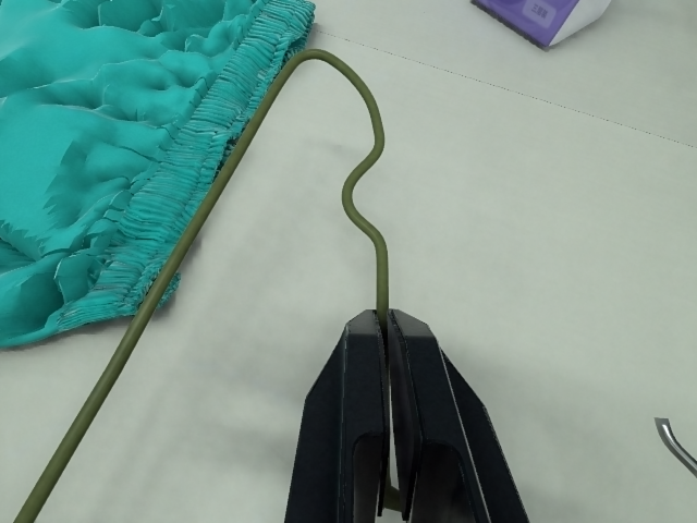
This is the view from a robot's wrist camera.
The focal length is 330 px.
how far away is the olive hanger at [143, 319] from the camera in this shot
In this image, the depth of the olive hanger at [143, 319] is roughly 10.4 cm.
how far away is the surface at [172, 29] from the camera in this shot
In this image, the depth of the surface at [172, 29] is roughly 23.4 cm.
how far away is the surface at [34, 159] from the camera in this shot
In this image, the depth of the surface at [34, 159] is roughly 15.7 cm.
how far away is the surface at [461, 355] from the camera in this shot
In this image, the depth of the surface at [461, 355] is roughly 16.2 cm.
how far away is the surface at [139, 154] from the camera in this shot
In this image, the depth of the surface at [139, 154] is roughly 18.1 cm.
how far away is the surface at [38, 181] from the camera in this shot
In this image, the depth of the surface at [38, 181] is roughly 15.5 cm.
